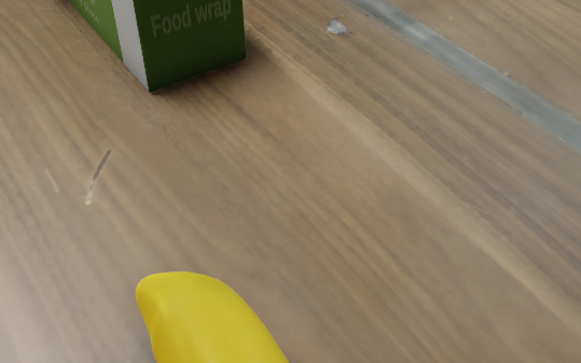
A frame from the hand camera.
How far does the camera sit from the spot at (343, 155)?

About 0.357 metres.

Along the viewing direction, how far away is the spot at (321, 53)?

I'd estimate 0.423 metres.

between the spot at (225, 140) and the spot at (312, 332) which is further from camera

The spot at (225, 140) lies farther out.

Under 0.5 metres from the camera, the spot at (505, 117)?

Yes.

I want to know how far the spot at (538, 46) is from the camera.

The camera is 0.423 metres from the spot at (538, 46).

